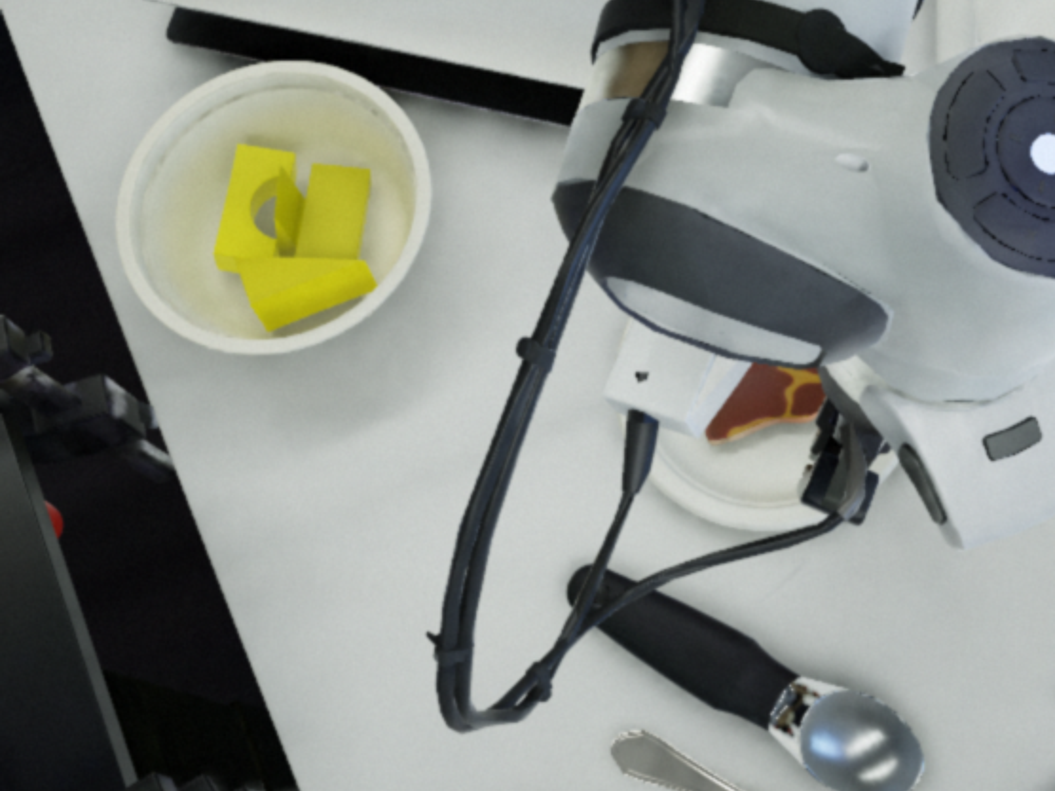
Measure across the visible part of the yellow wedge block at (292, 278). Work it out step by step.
Actual size ≈ 4.9 cm
Edge pixels: (248, 296), (342, 259)
Apparent size = √((342 − 248)² + (296 − 259)²) = 101 px
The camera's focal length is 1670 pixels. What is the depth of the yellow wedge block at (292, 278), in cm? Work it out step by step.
Distance from the camera = focal length × actual size / apparent size = 1670 × 4.9 / 101 = 81.0 cm
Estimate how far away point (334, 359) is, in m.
0.845
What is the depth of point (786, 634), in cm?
78.5
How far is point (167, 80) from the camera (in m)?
0.905
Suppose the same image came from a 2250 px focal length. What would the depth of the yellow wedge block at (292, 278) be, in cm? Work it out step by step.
Distance from the camera = focal length × actual size / apparent size = 2250 × 4.9 / 101 = 109.2 cm
